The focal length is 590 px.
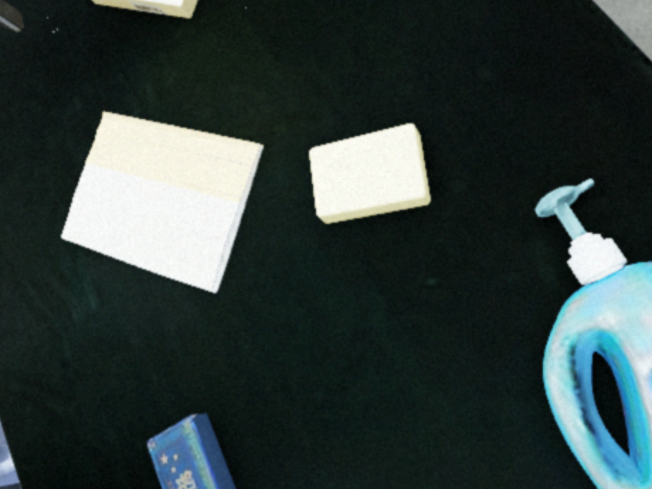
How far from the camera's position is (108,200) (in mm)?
640

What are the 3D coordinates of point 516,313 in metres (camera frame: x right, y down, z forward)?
(0.152, 0.056, 0.474)

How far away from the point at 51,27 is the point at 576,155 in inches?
25.01

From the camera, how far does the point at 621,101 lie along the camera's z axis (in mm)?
481

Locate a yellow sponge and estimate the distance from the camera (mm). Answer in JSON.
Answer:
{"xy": [364, 167], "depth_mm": 519}

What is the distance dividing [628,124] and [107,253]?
508 millimetres

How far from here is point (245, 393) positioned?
54.2 cm

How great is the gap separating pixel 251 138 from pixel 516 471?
38.7 cm

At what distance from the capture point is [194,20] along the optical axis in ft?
2.156

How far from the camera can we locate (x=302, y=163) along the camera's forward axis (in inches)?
22.49

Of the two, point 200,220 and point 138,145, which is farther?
point 138,145

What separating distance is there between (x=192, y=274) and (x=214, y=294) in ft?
0.101

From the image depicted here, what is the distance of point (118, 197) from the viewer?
63.6 centimetres

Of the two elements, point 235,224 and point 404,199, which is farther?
point 235,224

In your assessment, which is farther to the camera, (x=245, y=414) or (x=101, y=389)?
(x=101, y=389)

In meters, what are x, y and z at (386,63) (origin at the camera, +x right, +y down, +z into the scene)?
(0.056, -0.171, 0.562)

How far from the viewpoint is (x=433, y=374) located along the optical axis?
487 millimetres

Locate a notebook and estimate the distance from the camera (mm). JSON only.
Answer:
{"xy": [146, 169], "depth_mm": 629}

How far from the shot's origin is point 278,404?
0.528 metres
